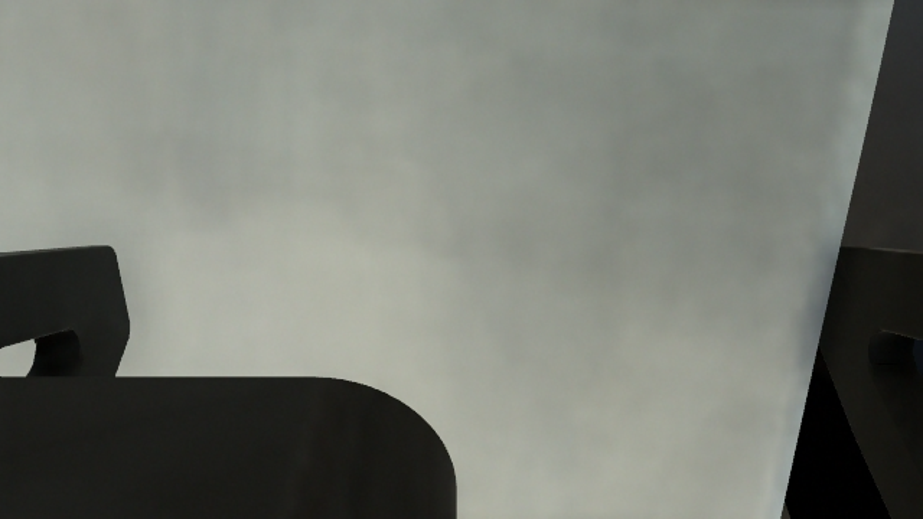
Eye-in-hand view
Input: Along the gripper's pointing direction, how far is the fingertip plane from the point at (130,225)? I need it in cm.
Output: Around 1.9cm.
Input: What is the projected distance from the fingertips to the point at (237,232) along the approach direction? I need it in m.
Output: Around 0.014m.
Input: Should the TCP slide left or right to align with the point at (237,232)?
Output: Left.
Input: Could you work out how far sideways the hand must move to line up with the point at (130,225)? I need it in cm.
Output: Left: 5.6cm.
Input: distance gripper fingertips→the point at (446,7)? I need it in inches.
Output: Around 1.5in.
